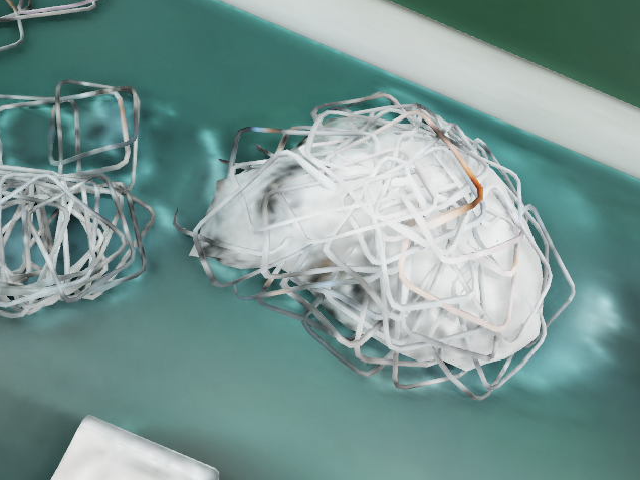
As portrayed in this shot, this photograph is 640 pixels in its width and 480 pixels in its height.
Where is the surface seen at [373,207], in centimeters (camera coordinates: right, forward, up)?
(2.4, 26.2, 1.4)

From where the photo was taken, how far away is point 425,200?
10.34 inches

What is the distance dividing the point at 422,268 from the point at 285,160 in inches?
3.29

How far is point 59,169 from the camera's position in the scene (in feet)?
0.876

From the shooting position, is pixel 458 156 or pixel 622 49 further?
pixel 622 49

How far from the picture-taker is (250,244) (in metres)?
0.268

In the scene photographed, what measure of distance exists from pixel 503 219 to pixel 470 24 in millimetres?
144

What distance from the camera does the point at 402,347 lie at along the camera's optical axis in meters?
0.254

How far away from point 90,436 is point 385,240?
144 mm

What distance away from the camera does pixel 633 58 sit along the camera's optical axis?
1.228 feet

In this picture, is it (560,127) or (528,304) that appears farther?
(560,127)

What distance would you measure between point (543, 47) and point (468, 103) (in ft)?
0.235

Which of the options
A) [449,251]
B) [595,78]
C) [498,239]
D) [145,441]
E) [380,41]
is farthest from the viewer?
[595,78]

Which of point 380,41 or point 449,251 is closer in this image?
point 449,251

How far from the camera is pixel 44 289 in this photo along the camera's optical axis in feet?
0.787

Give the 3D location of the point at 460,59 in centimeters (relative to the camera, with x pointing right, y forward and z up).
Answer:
(8.1, 34.2, 10.3)

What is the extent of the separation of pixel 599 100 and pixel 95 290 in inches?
11.76

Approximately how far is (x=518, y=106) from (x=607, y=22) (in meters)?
0.101

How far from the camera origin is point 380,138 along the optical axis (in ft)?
0.940

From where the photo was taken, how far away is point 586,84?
359 mm

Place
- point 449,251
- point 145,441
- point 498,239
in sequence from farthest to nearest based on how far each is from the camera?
point 498,239, point 449,251, point 145,441

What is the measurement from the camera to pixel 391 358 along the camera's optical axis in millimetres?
267

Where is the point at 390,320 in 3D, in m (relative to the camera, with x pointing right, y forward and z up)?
(0.031, 0.263, -0.036)
